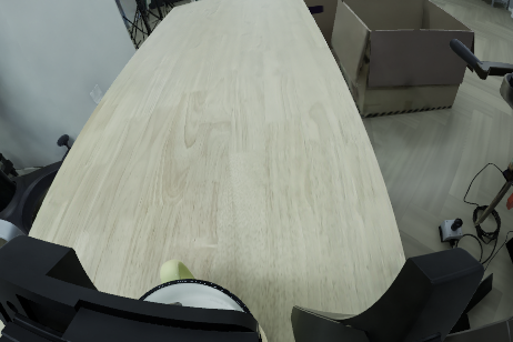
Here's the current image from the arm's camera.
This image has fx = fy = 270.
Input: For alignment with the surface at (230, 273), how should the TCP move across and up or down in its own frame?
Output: 9 mm to the left, 51 mm down.
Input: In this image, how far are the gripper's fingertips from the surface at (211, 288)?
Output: ~25 mm.
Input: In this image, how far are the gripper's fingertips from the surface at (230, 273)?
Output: ~107 mm.
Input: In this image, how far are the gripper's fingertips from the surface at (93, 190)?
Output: ~311 mm.
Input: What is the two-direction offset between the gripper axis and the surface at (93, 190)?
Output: 221 mm to the left, 23 mm down.
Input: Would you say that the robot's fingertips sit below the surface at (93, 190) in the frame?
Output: Yes.
